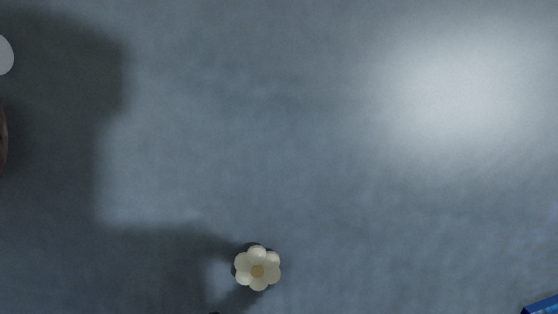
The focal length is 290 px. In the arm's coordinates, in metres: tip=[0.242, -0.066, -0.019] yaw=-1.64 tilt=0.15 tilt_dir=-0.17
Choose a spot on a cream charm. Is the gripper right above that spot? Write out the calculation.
Cream charm: pixel (248, 264)
Going straight down, the gripper lands at: (276, 273)
Offset right in the image: about -0.012 m
Offset up in the image: about 0.004 m
Image right, in the arm's axes = (cos(yaw), sin(yaw)) = (cos(-1.64), sin(-1.64)) = (-0.069, -0.998)
Image up, in the arm's axes = (-sin(yaw), cos(yaw)) = (0.998, -0.069)
Move = offset right * image right + offset up * image up = -0.012 * (-0.069, -0.998) + 0.004 * (0.998, -0.069) = (0.005, 0.012) m
Target = tip + move = (0.242, -0.066) + (0.005, 0.012) = (0.247, -0.054) m
Length of the move = sqrt(0.005^2 + 0.012^2) = 0.013 m
Lined up (within 0.02 m)? 0.013 < 0.02, so yes
